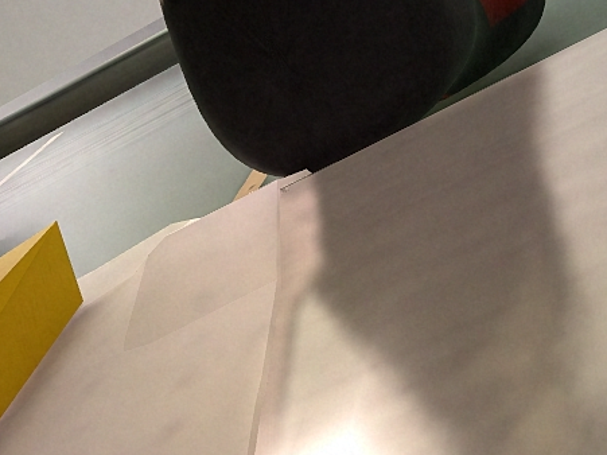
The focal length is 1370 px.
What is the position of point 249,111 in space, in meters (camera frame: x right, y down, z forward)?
(-0.012, -0.026, 0.313)

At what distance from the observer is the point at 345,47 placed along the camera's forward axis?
0.305 metres

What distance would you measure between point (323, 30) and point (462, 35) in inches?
1.97

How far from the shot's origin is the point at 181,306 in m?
0.250

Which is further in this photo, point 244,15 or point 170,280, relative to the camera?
point 244,15

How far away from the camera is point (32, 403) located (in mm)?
245

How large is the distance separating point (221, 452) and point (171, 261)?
0.100 m

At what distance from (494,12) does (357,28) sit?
0.362 ft

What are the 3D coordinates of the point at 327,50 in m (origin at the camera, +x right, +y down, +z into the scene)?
(0.005, -0.039, 0.304)

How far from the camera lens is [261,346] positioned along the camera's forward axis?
0.209 m

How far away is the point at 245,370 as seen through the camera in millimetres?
202

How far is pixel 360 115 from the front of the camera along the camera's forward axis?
30.8cm

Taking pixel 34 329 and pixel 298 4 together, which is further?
pixel 298 4

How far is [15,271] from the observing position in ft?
0.865

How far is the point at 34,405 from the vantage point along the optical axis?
24.3cm

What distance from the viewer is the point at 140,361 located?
9.21 inches

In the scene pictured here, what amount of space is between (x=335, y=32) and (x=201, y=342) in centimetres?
10.2

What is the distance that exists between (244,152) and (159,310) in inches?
3.07

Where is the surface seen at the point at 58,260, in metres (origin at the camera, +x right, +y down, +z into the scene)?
(-0.050, 0.007, 0.283)
